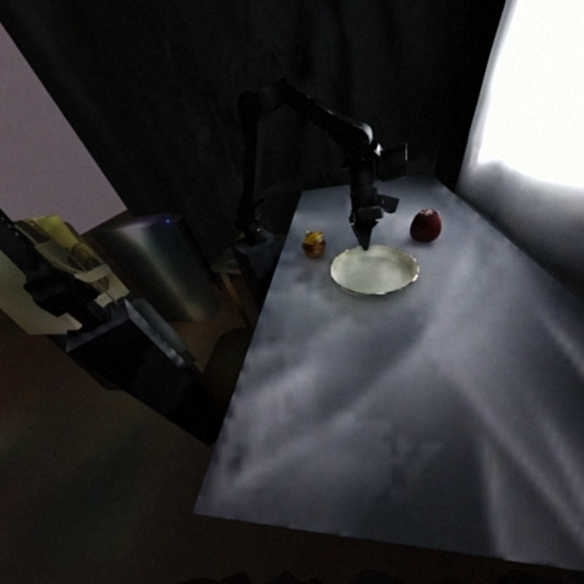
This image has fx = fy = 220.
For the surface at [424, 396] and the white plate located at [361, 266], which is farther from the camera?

white plate located at [361, 266]

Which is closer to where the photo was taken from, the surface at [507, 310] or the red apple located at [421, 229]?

surface at [507, 310]

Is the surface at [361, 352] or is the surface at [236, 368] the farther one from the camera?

surface at [236, 368]

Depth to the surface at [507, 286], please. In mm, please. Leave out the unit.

416

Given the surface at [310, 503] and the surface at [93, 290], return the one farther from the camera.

surface at [93, 290]

